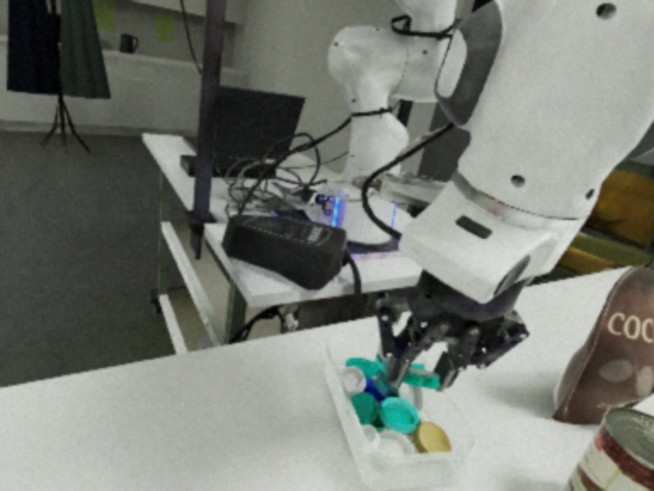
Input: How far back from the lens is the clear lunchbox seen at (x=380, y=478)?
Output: approx. 14.8 in
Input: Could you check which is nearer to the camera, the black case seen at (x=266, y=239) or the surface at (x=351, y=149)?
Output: the black case seen at (x=266, y=239)
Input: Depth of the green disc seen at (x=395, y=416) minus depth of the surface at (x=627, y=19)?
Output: approx. 10.1 in
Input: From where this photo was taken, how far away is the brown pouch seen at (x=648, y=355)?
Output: approx. 19.3 in
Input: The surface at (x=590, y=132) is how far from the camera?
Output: approx. 8.6 in
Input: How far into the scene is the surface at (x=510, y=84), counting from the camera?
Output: approx. 9.3 in
